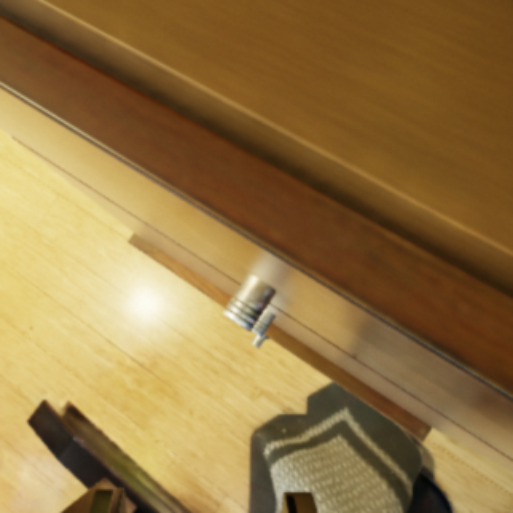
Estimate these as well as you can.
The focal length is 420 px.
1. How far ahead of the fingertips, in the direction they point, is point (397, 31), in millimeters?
10 mm
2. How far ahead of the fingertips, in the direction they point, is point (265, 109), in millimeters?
7 mm
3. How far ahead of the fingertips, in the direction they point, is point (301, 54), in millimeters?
11 mm
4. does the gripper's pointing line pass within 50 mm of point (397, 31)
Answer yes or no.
no
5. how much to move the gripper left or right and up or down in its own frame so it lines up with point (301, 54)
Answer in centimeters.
right by 2 cm; up by 10 cm
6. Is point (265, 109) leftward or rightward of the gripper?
right
